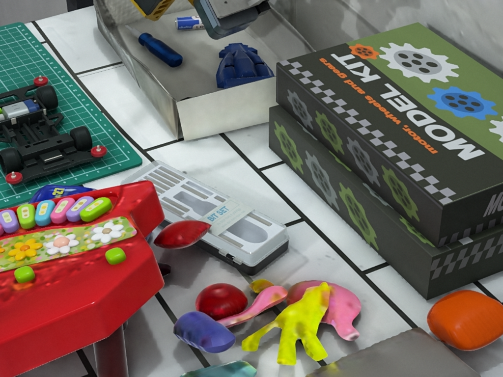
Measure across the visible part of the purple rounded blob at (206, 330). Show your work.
Physical size ≈ 2.3 cm
Endpoints: (196, 348), (213, 319)
Size in the image = √((213 − 196)² + (348 − 319)²) = 34 px
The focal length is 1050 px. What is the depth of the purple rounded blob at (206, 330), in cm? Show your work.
Distance = focal length × physical size / size in the image = 1050 × 2.3 / 34 = 71.0 cm
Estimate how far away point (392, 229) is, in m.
0.768
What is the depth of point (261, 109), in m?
0.934
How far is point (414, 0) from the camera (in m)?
0.948
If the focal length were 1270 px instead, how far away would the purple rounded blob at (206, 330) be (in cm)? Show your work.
Distance = focal length × physical size / size in the image = 1270 × 2.3 / 34 = 85.9 cm
